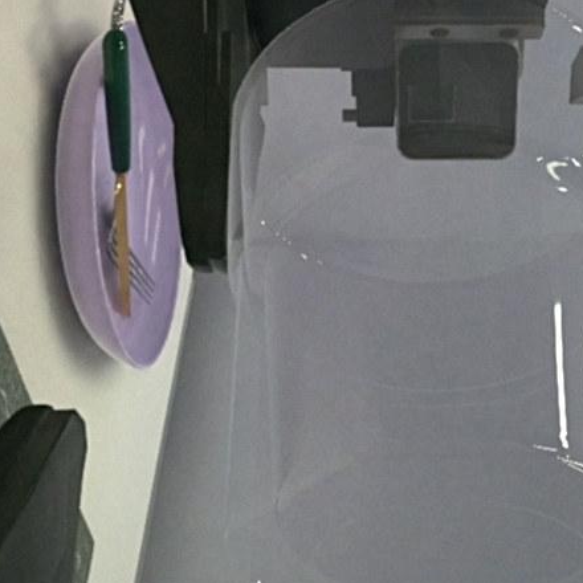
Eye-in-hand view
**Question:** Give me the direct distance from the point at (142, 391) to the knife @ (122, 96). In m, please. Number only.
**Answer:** 0.250

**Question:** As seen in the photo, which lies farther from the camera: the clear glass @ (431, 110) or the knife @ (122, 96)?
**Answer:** knife

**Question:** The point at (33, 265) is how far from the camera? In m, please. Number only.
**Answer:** 0.479

